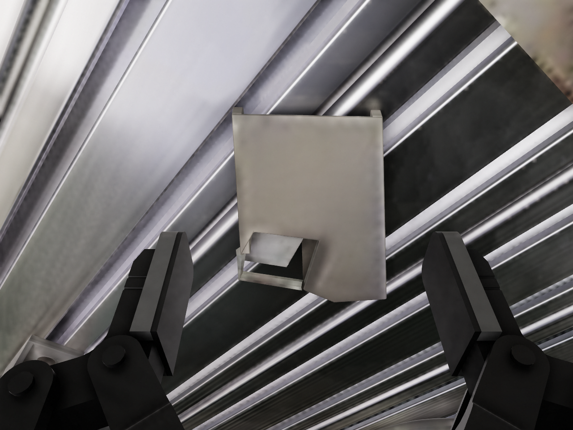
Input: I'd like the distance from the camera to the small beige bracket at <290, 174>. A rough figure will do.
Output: Approx. 0.13 m.
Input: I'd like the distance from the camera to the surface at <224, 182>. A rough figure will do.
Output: Approx. 0.15 m.
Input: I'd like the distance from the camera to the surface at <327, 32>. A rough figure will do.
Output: Approx. 0.13 m.
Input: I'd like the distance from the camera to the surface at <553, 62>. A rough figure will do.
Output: Approx. 0.12 m.
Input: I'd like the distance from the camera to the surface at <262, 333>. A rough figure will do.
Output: Approx. 0.24 m.
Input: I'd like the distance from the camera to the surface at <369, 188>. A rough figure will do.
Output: Approx. 0.14 m.
